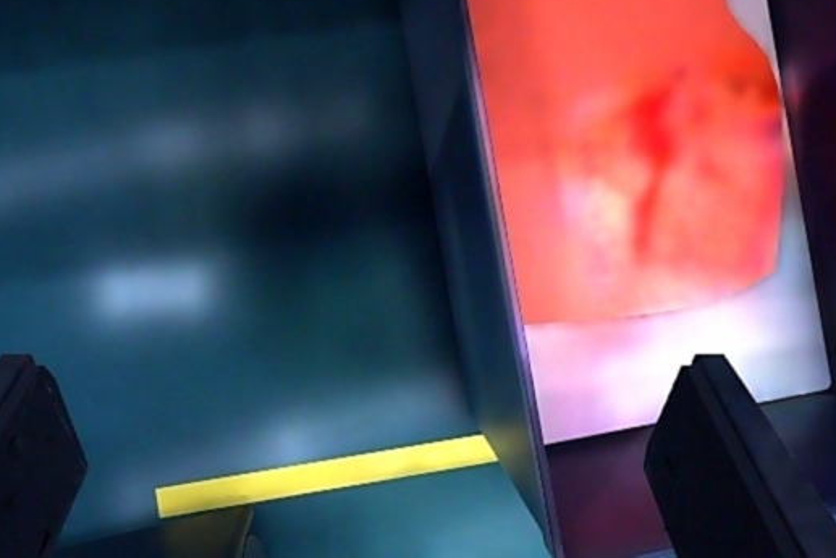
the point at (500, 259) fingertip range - 16.1 inches
